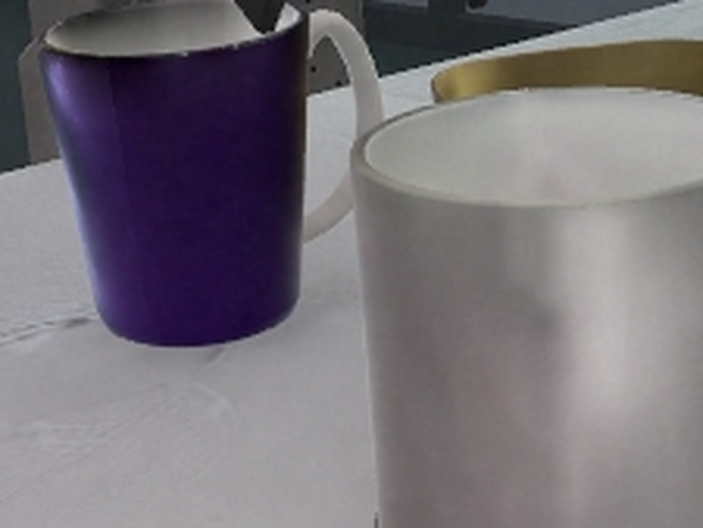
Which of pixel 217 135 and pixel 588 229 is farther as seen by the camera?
pixel 217 135

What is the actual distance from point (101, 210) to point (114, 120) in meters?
0.030

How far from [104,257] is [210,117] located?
5.6 cm

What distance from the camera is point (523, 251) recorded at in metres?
0.333

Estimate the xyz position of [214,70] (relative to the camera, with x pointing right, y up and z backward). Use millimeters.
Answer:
(-37, 52, -473)

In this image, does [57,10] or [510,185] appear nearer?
[510,185]

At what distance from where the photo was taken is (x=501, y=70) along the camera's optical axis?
64.2 centimetres

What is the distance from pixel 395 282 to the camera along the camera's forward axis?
0.353m

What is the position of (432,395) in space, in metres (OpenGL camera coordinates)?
(0.016, -0.026, -0.354)

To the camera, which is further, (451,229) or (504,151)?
(504,151)

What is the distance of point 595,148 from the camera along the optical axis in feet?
1.335

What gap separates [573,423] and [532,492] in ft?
0.056

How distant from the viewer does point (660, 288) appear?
13.25 inches

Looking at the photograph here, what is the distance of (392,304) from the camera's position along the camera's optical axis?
35.6cm

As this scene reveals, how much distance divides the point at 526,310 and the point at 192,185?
0.556 ft

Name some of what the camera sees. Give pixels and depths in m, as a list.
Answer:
- blue-purple mug (226,185): 0.488 m

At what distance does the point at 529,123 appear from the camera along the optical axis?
1.335 feet

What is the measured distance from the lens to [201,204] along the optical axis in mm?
488
